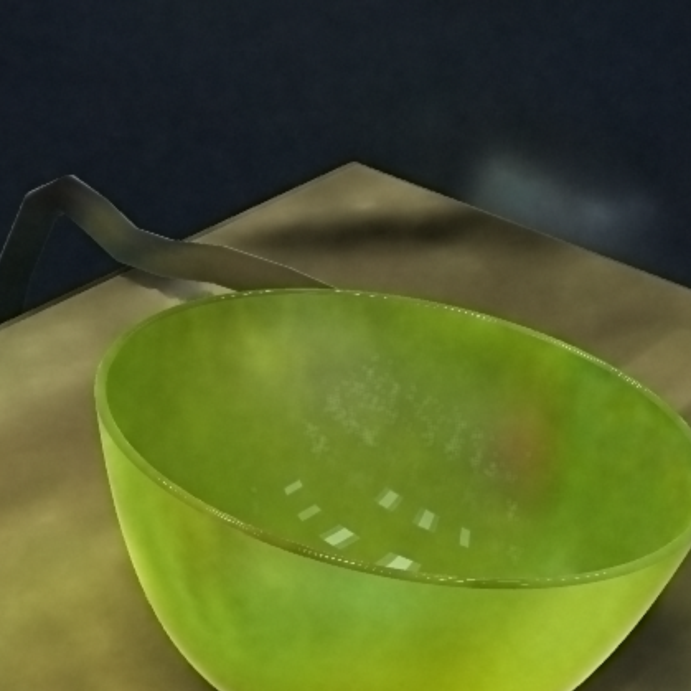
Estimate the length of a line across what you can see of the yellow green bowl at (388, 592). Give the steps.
Physical size ~ 10.6 cm
Edges: (104, 452), (660, 591)
Size in the image = sqrt((660 - 104)**2 + (591 - 452)**2) = 573 px
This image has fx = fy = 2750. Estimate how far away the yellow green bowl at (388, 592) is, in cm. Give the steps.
Depth = focal length * physical size / size in the image = 2750 * 10.6 / 573 = 50.9 cm
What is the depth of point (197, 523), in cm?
49.7
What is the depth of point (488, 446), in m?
0.589
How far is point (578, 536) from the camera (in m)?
0.573
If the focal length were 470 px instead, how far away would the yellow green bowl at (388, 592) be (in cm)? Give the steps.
Depth = focal length * physical size / size in the image = 470 * 10.6 / 573 = 8.7 cm
